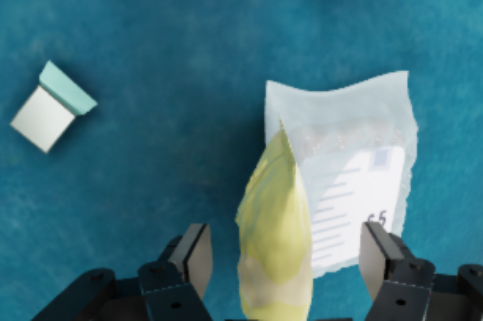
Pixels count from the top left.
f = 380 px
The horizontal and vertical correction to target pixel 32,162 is 12.2 centimetres left and 3.5 centimetres up.
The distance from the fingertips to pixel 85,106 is 10.6 centimetres.
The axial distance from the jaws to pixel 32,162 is 1.4 centimetres.
